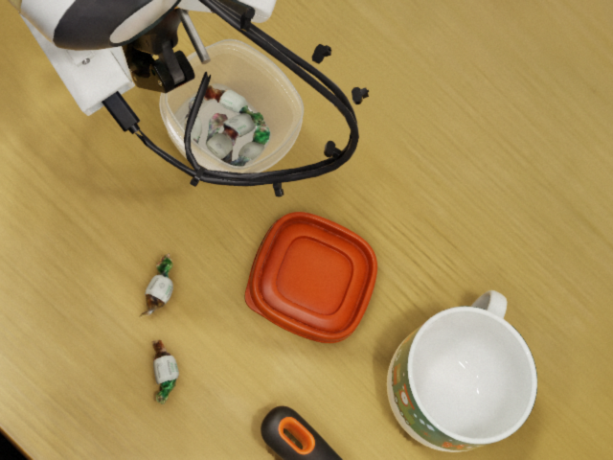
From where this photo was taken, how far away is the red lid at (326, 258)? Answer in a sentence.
The camera sees the red lid at (326, 258) at a depth of 1146 mm.
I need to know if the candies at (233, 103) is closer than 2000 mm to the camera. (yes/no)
Yes.
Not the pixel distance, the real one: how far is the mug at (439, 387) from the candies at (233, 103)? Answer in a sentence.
The direct distance between the mug at (439, 387) and the candies at (233, 103) works out to 325 mm.
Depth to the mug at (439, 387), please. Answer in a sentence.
The estimated depth of the mug at (439, 387) from the camera is 1134 mm.
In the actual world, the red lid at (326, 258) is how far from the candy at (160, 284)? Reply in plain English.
Straight-line distance, the red lid at (326, 258) to the candy at (160, 284): 160 mm.
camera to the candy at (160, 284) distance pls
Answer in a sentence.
The camera is separated from the candy at (160, 284) by 1085 mm.
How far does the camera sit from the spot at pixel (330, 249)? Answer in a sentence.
The spot at pixel (330, 249) is at a depth of 1150 mm.
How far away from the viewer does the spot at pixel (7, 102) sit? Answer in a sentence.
Seen from the camera, the spot at pixel (7, 102) lies at a depth of 1116 mm.
